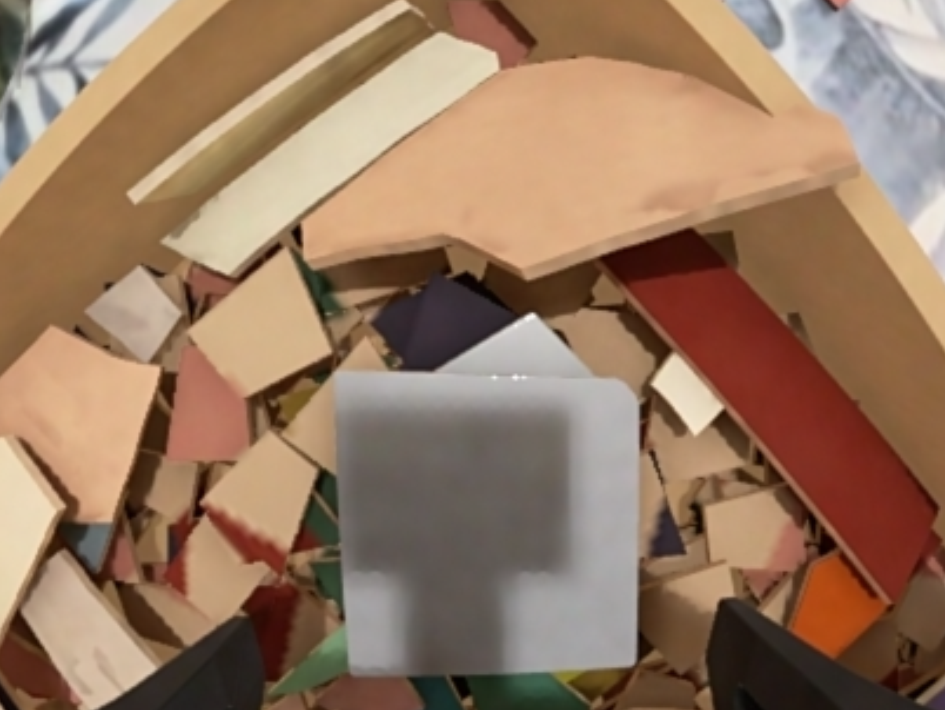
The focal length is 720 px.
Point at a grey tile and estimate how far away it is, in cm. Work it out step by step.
Location: (461, 494)
Edges: (338, 524), (638, 524)
Apparent size = 638 - 338 = 300 px
Real size ≈ 6.4 cm
Depth = focal length * real size / apparent size = 720 * 6.4 / 300 = 15.4 cm
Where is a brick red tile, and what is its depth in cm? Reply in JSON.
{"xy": [894, 508], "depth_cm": 16.7}
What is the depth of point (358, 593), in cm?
15.0
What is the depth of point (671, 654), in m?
0.178
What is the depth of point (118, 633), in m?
0.161
